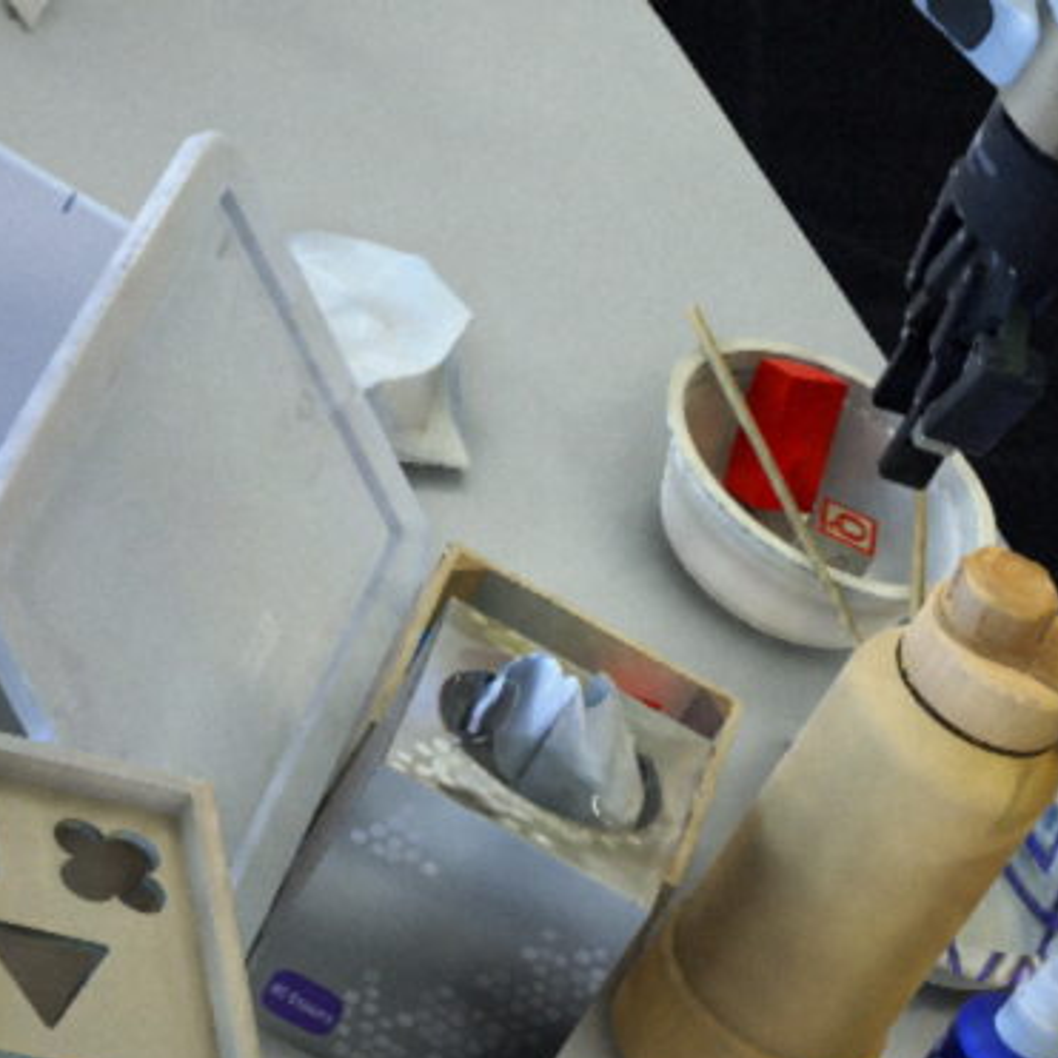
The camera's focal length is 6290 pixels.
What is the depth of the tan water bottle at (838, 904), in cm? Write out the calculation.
Physical size ≈ 8.9 cm
Edge pixels: (733, 830), (931, 969)
Size in pixels = √((931 - 733)² + (969 - 830)²) = 242 px
Depth = focal length × physical size / size in pixels = 6290 × 8.9 / 242 = 231.3 cm
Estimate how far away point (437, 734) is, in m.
2.23
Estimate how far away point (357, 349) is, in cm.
255.6
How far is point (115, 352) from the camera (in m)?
2.30
